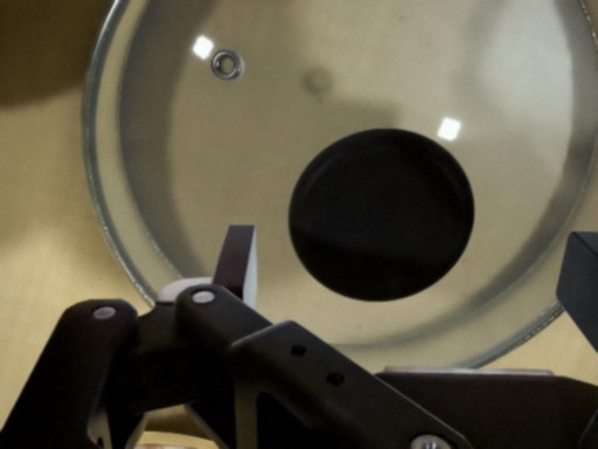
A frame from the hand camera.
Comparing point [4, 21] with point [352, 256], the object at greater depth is point [4, 21].
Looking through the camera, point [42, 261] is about 26 centimeters away.
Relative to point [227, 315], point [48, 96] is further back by 12 centimeters.
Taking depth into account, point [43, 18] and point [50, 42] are 1 centimeter apart.
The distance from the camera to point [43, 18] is 22 centimeters.
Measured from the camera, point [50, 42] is 22 centimeters away.
